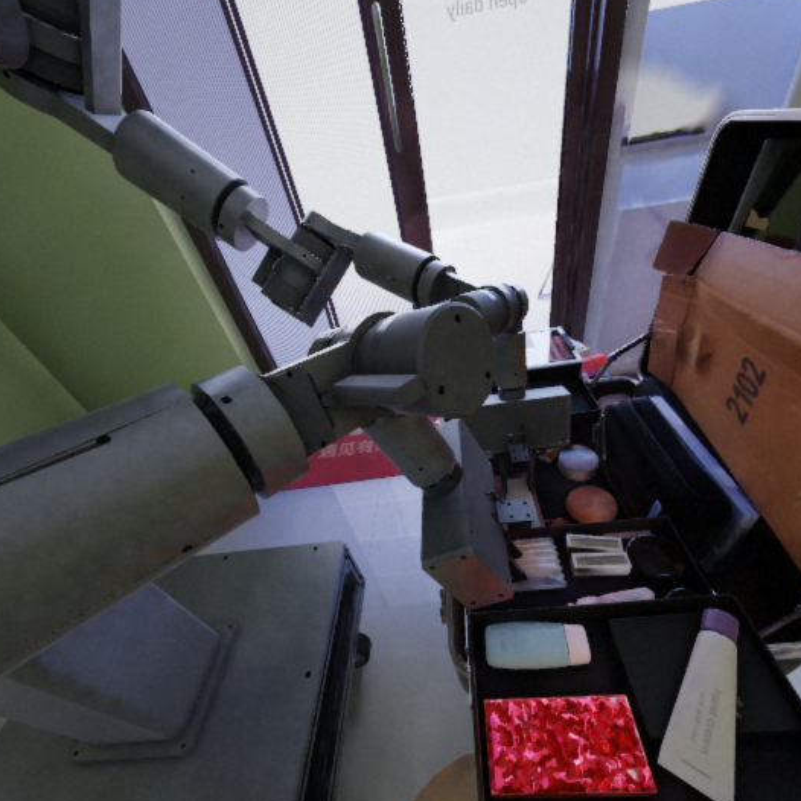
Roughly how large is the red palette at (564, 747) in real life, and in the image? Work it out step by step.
Physical size ≈ 12.1 cm
Edge pixels: (487, 750), (642, 744)
Size in pixels = sqrt((642 - 487)^2 + (750 - 744)^2) = 155 px
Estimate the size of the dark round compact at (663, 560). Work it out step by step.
Physical size ≈ 5.9 cm
Edge pixels: (630, 560), (684, 560)
Size in pixels = 684 - 630 = 54 px
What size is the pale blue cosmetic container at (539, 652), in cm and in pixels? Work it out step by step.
Physical size ≈ 7.5 cm
Edge pixels: (486, 644), (566, 644)
Size in pixels = 566 - 486 = 80 px
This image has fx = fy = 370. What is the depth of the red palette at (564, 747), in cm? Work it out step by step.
Distance = focal length * physical size / size in pixels = 370 * 12.1 / 155 = 28.9 cm
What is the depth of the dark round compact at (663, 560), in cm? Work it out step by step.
Distance = focal length * physical size / size in pixels = 370 * 5.9 / 54 = 40.4 cm
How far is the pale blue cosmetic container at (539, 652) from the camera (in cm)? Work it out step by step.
Distance = focal length * physical size / size in pixels = 370 * 7.5 / 80 = 34.7 cm
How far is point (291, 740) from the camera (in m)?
0.54
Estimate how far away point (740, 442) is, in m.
0.48
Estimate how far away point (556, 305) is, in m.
1.68
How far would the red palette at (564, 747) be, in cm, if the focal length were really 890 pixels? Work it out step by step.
Distance = focal length * physical size / size in pixels = 890 * 12.1 / 155 = 69.5 cm
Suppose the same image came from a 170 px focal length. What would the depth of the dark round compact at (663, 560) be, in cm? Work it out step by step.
Distance = focal length * physical size / size in pixels = 170 * 5.9 / 54 = 18.6 cm
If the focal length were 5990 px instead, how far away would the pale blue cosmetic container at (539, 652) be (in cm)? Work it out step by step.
Distance = focal length * physical size / size in pixels = 5990 * 7.5 / 80 = 561.6 cm
